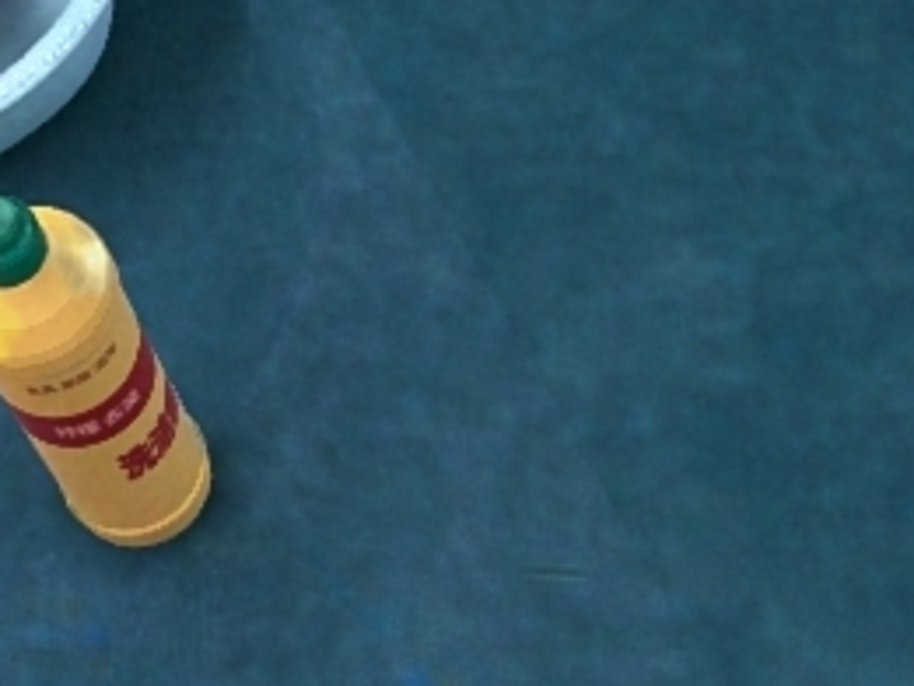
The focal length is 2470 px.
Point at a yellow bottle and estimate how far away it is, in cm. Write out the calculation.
Position in the image: (103, 400)
Edge pixels: (17, 422), (150, 344)
Apparent span = √((150 - 17)² + (422 - 344)²) = 154 px
Real span ≈ 5.8 cm
Distance from the camera = focal length · real span / apparent span = 2470 · 5.8 / 154 = 93.0 cm
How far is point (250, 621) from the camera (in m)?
1.01
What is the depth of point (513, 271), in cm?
105.7
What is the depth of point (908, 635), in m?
0.95
